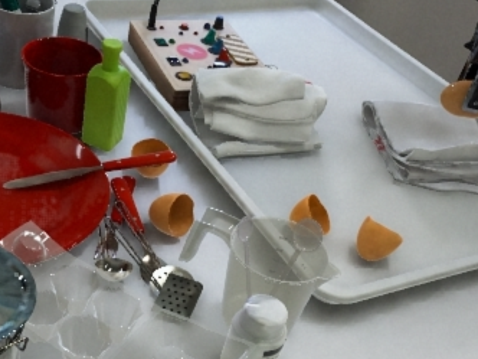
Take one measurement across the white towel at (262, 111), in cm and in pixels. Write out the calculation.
Actual size ≈ 15.8 cm
Opposite edges: (190, 114), (323, 110)
Apparent size = √((323 − 190)² + (114 − 110)²) = 133 px
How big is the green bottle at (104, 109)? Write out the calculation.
Actual size ≈ 12.1 cm
Opposite edges: (99, 148), (114, 39)
Apparent size = √((114 − 99)² + (148 − 39)²) = 110 px
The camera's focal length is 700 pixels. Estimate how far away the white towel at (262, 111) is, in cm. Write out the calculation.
Depth = focal length × actual size ÷ apparent size = 700 × 15.8 ÷ 133 = 83.2 cm
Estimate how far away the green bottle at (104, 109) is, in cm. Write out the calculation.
Depth = focal length × actual size ÷ apparent size = 700 × 12.1 ÷ 110 = 77.0 cm
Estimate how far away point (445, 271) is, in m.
0.680
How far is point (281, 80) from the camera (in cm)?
81.4
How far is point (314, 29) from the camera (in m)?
1.134
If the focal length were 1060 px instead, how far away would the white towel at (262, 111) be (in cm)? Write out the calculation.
Depth = focal length × actual size ÷ apparent size = 1060 × 15.8 ÷ 133 = 125.9 cm
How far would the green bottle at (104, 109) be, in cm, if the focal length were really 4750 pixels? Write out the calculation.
Depth = focal length × actual size ÷ apparent size = 4750 × 12.1 ÷ 110 = 522.5 cm
